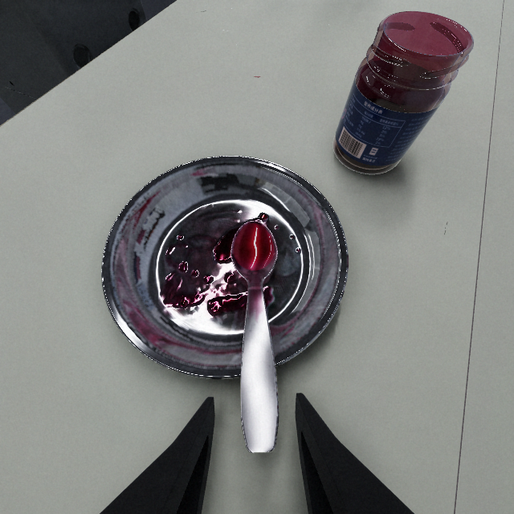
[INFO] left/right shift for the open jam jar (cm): 7.6 to the right
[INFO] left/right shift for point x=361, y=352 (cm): 6.2 to the right
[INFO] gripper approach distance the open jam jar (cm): 7.4
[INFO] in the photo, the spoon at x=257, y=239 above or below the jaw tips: above
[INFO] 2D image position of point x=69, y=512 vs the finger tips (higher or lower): lower
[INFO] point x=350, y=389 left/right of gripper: right
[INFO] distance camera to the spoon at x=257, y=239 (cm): 16.4
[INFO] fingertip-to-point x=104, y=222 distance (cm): 15.8
